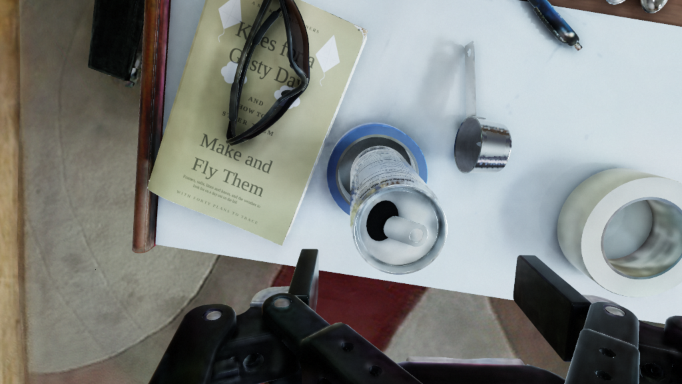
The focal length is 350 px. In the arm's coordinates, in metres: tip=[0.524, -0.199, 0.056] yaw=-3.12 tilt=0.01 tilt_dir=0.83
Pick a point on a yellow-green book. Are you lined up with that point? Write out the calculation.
Yellow-green book: pixel (236, 185)
Going straight down, the gripper lands at: (399, 230)
Error right in the picture ≈ -0.132 m
Error up in the picture ≈ -0.008 m (measured in the arm's xy plane; from this camera angle, the point appears above the landing spot)
Picture right, in the arm's axes = (cos(yaw), sin(yaw)) = (cos(-3.12), sin(-3.12)) = (-1.000, -0.022)
Picture up, in the arm's axes = (-sin(yaw), cos(yaw)) = (0.022, -1.000)
Move = error right * picture right + error up * picture up = -0.132 * (-1.000, -0.022) + (-0.008) * (0.022, -1.000) = (0.132, 0.011) m
Target = tip + move = (0.524, -0.199) + (0.132, 0.011) = (0.656, -0.188) m
Distance to move = sqrt(0.132^2 + 0.011^2) = 0.132 m
Lined up (within 0.02 m)? 0.132 >= 0.02, so no
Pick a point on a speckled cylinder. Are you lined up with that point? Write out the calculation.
Speckled cylinder: pixel (387, 192)
Going straight down, the gripper lands at: (399, 230)
Error right in the picture ≈ -0.008 m
Error up in the picture ≈ 0.021 m
Picture right, in the arm's axes = (cos(yaw), sin(yaw)) = (cos(-3.12), sin(-3.12)) = (-1.000, -0.022)
Picture up, in the arm's axes = (-sin(yaw), cos(yaw)) = (0.022, -1.000)
Move = error right * picture right + error up * picture up = -0.008 * (-1.000, -0.022) + 0.021 * (0.022, -1.000) = (0.008, -0.021) m
Target = tip + move = (0.524, -0.199) + (0.008, -0.021) = (0.532, -0.220) m
Distance to move = sqrt(0.008^2 + (-0.021)^2) = 0.022 m
Lined up (within 0.02 m)? 0.022 >= 0.02, so no
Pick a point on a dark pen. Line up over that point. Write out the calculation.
Dark pen: pixel (538, 3)
Going straight down, the gripper lands at: (399, 230)
Error right in the picture ≈ 0.136 m
Error up in the picture ≈ 0.161 m
Picture right, in the arm's axes = (cos(yaw), sin(yaw)) = (cos(-3.12), sin(-3.12)) = (-1.000, -0.022)
Picture up, in the arm's axes = (-sin(yaw), cos(yaw)) = (0.022, -1.000)
Move = error right * picture right + error up * picture up = 0.136 * (-1.000, -0.022) + 0.161 * (0.022, -1.000) = (-0.132, -0.164) m
Target = tip + move = (0.524, -0.199) + (-0.132, -0.164) = (0.392, -0.363) m
Distance to move = sqrt((-0.132)^2 + (-0.164)^2) = 0.211 m
Lined up before moving (within 0.02 m)? 0.211 >= 0.02, so no
